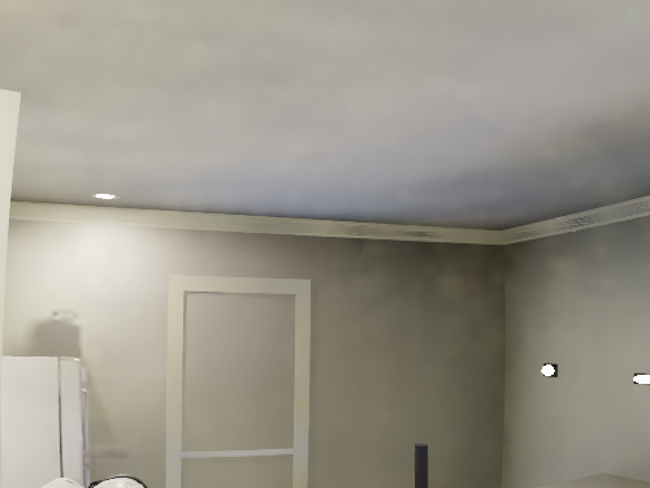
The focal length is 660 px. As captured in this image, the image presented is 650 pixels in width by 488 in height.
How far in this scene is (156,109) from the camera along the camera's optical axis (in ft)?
6.236

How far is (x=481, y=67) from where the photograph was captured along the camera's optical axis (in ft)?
5.238

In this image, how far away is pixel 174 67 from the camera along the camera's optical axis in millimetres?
1573

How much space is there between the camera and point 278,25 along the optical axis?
53.53 inches

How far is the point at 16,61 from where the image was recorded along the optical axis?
1.471 metres

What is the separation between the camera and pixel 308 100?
185.5 centimetres

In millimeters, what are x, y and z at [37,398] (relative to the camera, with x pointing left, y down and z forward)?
(1159, 645, 2456)

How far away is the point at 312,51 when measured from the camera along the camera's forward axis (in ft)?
4.934

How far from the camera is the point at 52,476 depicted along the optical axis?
2441 mm

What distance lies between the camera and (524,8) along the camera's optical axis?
127.1 centimetres
